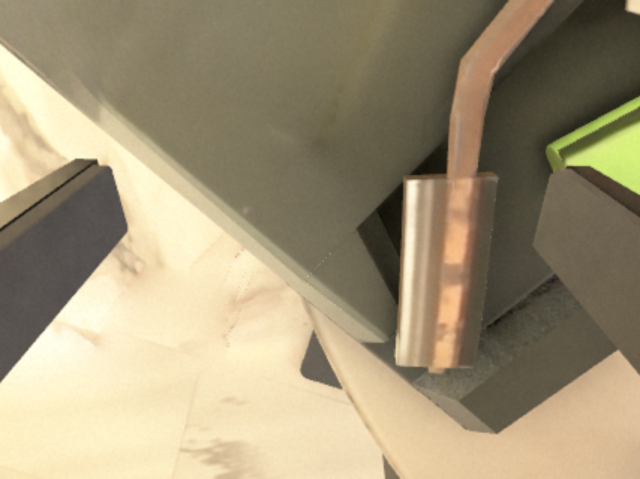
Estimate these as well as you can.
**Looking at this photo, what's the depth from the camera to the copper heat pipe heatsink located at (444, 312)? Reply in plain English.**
From the lens, the copper heat pipe heatsink located at (444, 312) is about 13.4 centimeters away.

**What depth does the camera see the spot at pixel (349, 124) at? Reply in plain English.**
The camera is separated from the spot at pixel (349, 124) by 12.4 centimeters.

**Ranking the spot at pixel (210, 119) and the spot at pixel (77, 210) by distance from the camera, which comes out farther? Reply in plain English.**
Between the spot at pixel (210, 119) and the spot at pixel (77, 210), the more distant from the lens is the spot at pixel (210, 119).

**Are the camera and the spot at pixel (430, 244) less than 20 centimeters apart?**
yes

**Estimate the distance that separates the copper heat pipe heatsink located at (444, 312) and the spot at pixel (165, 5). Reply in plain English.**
The Euclidean distance from the copper heat pipe heatsink located at (444, 312) to the spot at pixel (165, 5) measures 13.2 centimeters.

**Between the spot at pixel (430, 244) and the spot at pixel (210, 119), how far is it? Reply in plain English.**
The Euclidean distance from the spot at pixel (210, 119) to the spot at pixel (430, 244) measures 8.2 centimeters.

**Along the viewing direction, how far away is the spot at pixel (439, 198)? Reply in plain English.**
The spot at pixel (439, 198) has a depth from the camera of 12.0 centimeters.

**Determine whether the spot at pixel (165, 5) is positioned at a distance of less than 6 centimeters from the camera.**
no

